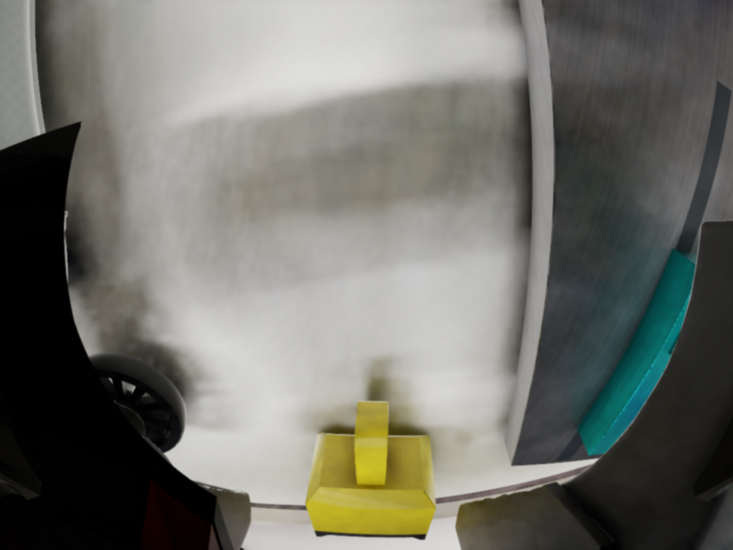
1. At what distance from the camera does point column 245, row 514 appear?
Looks like 9.4 centimetres.
2. Is point column 630, row 188 at less than 3.6 centimetres from the camera? Write 1 for yes and 0 for no.
0
3. I need to know: is point column 467, row 381 over 10 centimetres from the camera? Write 1 for yes and 0 for no.
1
4. Compute the depth of point column 506, row 410 in camera coordinates.
Close to 12.8 centimetres.
